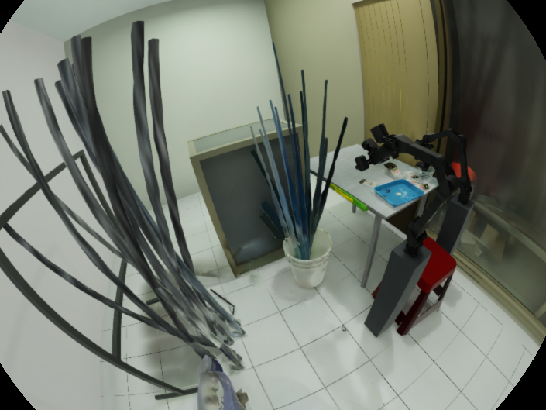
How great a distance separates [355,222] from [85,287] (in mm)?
2204

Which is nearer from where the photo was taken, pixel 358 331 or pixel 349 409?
pixel 349 409

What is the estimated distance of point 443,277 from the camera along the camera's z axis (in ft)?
2.92

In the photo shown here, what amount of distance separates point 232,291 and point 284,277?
1.449ft

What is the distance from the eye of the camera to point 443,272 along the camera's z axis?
90.1 cm

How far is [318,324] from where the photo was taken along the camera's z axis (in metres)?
1.30

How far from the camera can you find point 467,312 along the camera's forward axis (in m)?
1.00

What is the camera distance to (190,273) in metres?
0.90

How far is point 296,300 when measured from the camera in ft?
4.92

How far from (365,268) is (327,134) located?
65.67 inches

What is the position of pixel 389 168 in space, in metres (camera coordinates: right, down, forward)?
(0.798, -0.243, 1.315)

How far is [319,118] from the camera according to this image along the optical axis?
2.45m

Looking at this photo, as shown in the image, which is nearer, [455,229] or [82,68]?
[82,68]

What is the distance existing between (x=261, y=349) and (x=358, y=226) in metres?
1.46

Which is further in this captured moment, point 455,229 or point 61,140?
point 455,229

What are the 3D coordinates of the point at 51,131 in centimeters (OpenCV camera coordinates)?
(-63.1, -20.5, 35.1)

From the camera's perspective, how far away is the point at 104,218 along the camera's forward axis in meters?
0.53
